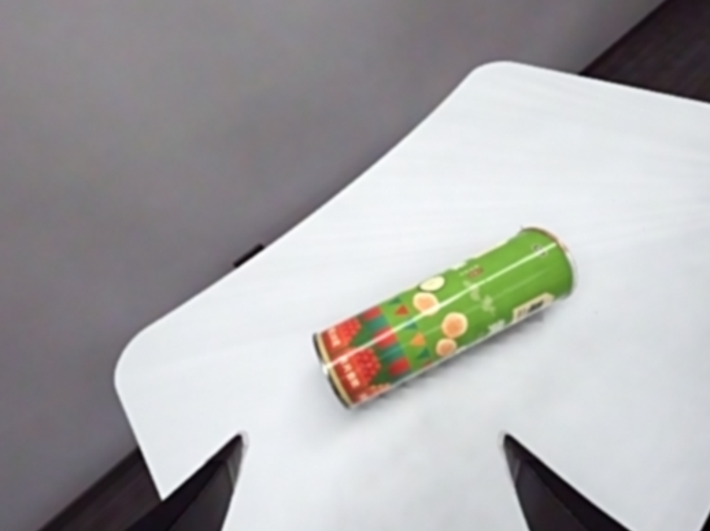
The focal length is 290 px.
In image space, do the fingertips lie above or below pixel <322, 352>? Below.
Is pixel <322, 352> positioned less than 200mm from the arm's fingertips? Yes.
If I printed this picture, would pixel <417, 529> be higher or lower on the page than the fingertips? Lower.
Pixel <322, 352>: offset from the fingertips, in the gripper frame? 35mm left, then 27mm down, then 107mm forward.
